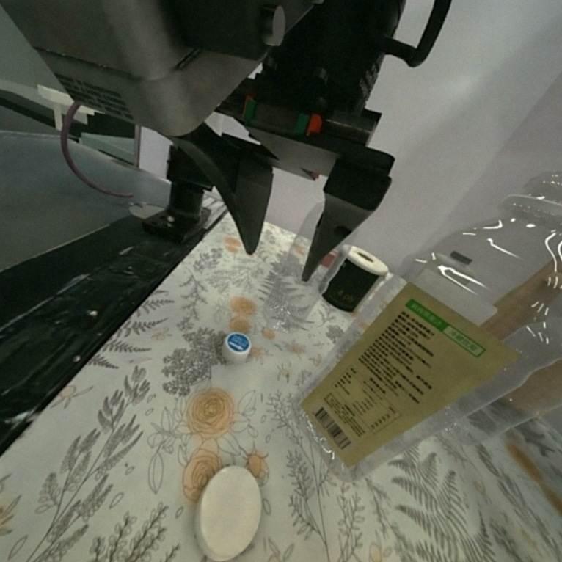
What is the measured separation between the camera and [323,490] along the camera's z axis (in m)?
0.163

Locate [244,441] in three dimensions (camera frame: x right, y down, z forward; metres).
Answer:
(-0.029, 0.132, 0.168)

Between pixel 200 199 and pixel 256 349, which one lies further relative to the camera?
pixel 200 199

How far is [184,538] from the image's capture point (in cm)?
11.9

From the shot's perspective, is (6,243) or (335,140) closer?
(335,140)

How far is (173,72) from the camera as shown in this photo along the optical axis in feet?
0.126

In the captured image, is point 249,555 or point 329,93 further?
point 249,555

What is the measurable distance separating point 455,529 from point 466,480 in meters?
0.063

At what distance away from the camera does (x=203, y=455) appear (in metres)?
0.151

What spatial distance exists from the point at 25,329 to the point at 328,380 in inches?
10.00

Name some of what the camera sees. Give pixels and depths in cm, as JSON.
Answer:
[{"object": "large clear bottle", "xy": [393, 358], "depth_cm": 12.3}]

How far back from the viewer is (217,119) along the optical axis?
32.0cm

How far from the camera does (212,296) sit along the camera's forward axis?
0.968ft

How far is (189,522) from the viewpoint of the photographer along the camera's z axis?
12.4cm

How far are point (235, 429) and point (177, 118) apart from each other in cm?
20.6

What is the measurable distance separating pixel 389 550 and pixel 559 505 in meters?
0.269

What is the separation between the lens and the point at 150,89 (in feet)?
0.129

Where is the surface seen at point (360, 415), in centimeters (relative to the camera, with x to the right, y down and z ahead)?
(5.5, 9.3, 14.1)
